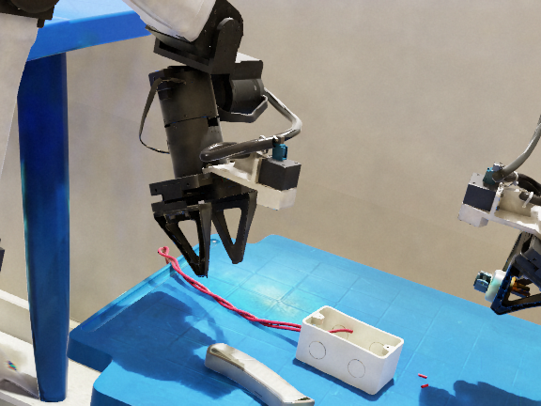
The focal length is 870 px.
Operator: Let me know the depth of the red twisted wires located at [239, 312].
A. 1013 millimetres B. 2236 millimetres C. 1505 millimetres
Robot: A
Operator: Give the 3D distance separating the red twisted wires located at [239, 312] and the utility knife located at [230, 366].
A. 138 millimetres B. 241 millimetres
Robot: A
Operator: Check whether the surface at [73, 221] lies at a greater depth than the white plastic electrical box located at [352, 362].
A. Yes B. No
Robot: A
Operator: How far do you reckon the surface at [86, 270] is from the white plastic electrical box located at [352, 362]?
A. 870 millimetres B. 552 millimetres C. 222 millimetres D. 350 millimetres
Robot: A
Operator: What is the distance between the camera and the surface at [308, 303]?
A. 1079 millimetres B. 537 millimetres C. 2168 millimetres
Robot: A
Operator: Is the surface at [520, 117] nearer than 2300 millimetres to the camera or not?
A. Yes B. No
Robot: A
